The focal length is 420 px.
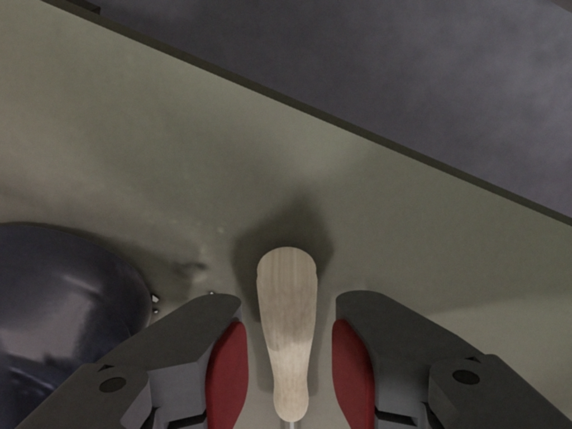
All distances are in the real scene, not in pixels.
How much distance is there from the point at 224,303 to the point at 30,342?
5.8 centimetres

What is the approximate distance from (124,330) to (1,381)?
38 millimetres

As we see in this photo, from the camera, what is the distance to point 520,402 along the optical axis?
0.088 m

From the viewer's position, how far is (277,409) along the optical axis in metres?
0.201

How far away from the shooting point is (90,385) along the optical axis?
3.85 inches

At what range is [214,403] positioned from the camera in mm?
114

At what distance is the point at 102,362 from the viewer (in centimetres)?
11.0

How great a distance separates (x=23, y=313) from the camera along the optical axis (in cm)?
12.7

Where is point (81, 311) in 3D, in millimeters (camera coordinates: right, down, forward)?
(-67, 32, 138)

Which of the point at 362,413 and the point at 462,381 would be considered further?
the point at 362,413

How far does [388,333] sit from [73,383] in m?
0.083

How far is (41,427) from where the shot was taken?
0.085 meters

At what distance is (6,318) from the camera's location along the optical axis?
124 mm

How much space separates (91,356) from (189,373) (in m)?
0.044

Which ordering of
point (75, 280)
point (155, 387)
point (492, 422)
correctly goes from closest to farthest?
1. point (492, 422)
2. point (155, 387)
3. point (75, 280)

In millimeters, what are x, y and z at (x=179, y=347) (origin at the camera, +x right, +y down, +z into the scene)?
(-30, 37, 117)

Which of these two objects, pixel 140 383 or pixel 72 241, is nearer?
pixel 140 383
